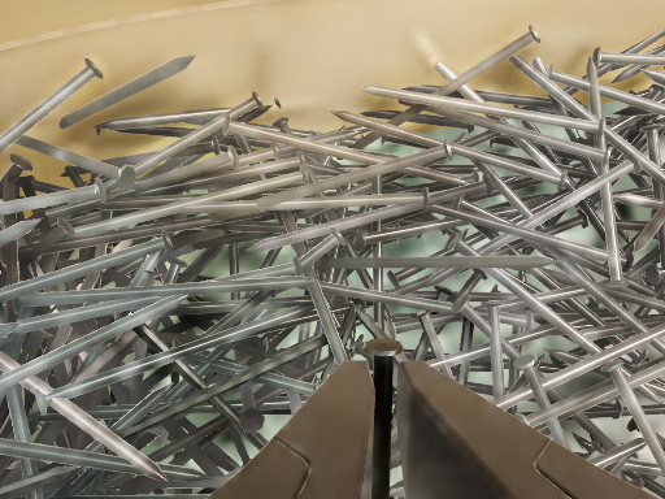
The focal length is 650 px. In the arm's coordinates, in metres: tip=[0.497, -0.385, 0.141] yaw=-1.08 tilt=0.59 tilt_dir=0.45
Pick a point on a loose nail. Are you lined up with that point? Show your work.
Loose nail: pixel (281, 239)
Going straight down, the gripper lands at: (344, 414)
Offset right in the image ≈ -0.018 m
Offset up in the image ≈ 0.048 m
Image right, in the arm's axes = (cos(yaw), sin(yaw)) = (cos(-1.08), sin(-1.08)) = (0.471, -0.882)
Image up, in the arm's axes = (-sin(yaw), cos(yaw)) = (0.882, 0.471)
Move = offset right × image right + offset up × image up = -0.018 × (0.471, -0.882) + 0.048 × (0.882, 0.471) = (0.034, 0.038) m
New position = tip + move = (0.497, -0.385) + (0.034, 0.038) = (0.531, -0.347) m
Length of the move = √(0.034² + 0.038²) = 0.051 m
Lined up (within 0.02 m)? 0.051 ≥ 0.02, so no
